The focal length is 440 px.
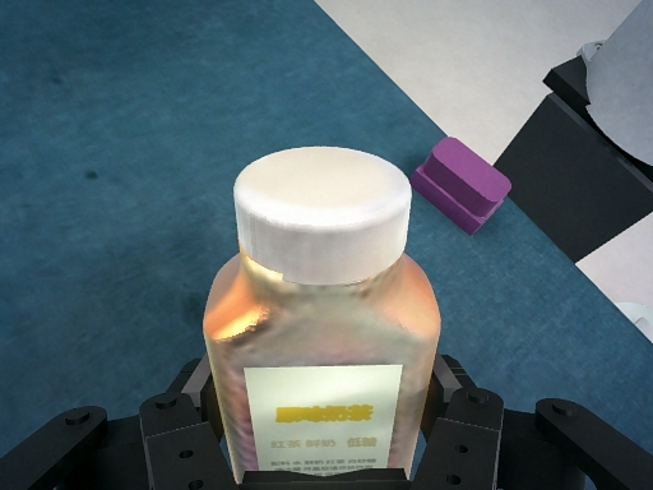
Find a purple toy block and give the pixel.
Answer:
(461, 193)

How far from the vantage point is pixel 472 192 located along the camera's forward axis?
300 mm

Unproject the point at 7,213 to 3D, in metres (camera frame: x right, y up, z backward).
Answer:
(-0.202, 0.020, -0.279)

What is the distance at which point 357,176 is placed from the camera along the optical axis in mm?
102

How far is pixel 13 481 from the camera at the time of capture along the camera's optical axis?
0.080 m

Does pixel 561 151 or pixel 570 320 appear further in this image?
pixel 561 151

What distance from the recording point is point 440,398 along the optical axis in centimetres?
11.6

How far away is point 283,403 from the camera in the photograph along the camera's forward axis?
11.6 centimetres

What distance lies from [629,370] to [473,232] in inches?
5.32

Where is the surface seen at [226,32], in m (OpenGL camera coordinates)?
(-0.088, 0.187, -0.388)

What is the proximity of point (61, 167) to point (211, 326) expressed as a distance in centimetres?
25.5

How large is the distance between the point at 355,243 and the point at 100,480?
7.8 cm

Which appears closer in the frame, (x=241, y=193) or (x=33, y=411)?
(x=241, y=193)

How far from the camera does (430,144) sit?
1.188ft

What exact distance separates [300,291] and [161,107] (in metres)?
0.294

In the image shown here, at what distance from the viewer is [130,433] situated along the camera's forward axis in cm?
10.4

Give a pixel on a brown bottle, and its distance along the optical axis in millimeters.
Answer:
(337, 394), 115 millimeters

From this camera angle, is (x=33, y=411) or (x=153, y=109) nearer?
(x=33, y=411)

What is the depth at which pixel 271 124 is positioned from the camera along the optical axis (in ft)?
1.136
